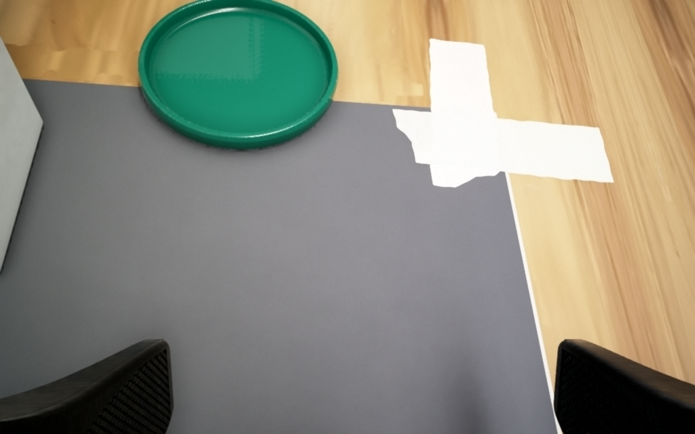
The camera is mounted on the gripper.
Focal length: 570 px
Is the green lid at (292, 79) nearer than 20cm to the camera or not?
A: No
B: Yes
A
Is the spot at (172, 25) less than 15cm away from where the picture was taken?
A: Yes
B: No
B
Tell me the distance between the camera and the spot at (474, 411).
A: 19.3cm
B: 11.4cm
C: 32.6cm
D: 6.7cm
A
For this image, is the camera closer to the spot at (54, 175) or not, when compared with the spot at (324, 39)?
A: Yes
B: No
A
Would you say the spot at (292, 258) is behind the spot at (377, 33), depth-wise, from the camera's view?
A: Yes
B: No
B
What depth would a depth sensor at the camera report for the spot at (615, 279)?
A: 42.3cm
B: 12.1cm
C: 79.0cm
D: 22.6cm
D
